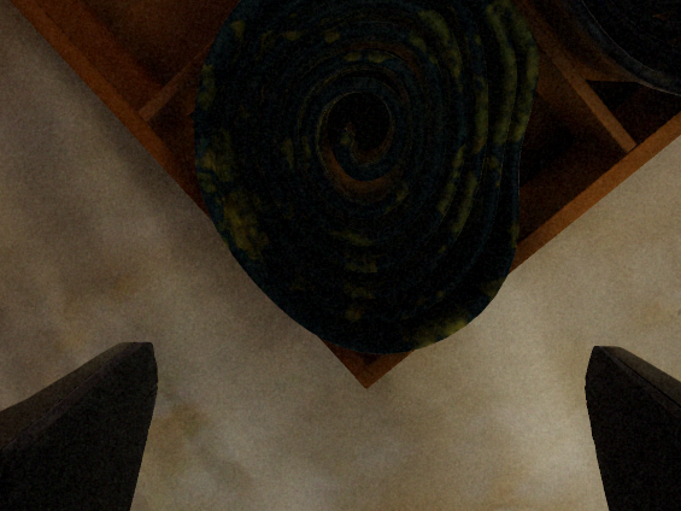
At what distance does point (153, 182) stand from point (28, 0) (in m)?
0.071

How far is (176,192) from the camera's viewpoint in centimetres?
24.1

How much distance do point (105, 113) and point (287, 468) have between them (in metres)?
0.129

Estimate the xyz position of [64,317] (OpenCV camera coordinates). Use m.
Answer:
(-0.090, 0.020, 0.251)

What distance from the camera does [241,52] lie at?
0.170 meters

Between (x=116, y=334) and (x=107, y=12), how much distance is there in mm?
100

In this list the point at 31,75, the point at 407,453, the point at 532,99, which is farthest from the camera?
the point at 407,453

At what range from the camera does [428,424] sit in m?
0.254

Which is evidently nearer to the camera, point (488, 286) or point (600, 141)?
point (488, 286)

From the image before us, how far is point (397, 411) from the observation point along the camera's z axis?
254mm

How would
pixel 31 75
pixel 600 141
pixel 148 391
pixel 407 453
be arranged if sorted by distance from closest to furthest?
pixel 148 391
pixel 600 141
pixel 31 75
pixel 407 453

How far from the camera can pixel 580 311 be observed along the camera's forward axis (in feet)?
0.801

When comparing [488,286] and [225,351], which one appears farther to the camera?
[225,351]

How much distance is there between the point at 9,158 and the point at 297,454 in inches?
5.21

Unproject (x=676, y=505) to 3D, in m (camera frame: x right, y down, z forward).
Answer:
(0.046, 0.034, 0.106)

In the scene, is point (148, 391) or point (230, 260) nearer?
point (148, 391)

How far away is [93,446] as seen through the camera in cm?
11.8

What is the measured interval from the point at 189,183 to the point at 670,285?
15.1 cm

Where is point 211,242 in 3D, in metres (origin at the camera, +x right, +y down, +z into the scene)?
(-0.041, -0.004, 0.244)

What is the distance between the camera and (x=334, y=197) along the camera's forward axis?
18.2 cm

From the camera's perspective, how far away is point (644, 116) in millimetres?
199

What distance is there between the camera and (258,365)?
9.92 inches

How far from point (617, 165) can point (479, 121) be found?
3.9 centimetres
